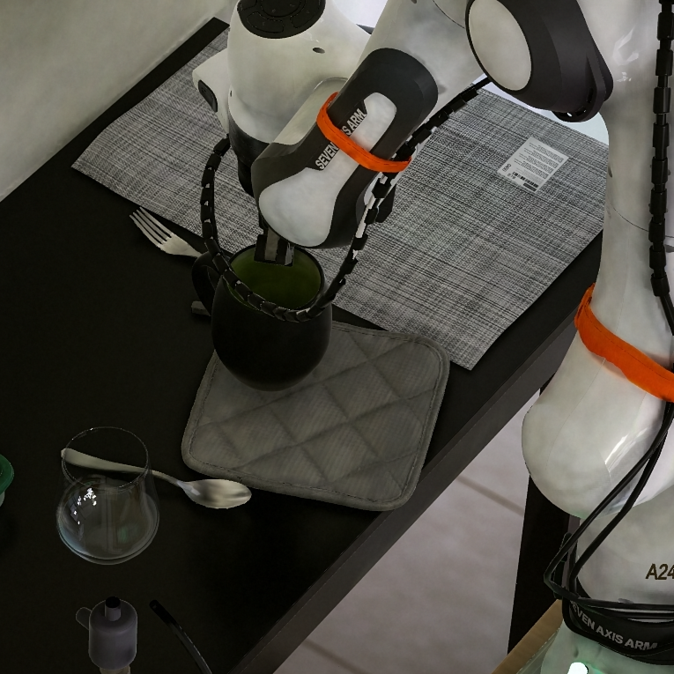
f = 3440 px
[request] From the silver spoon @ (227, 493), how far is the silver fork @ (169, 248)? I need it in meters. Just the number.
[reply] 0.31
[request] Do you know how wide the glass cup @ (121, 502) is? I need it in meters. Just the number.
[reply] 0.08
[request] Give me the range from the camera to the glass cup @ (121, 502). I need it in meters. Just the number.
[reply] 2.82
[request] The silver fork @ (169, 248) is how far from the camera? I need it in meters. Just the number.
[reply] 3.16
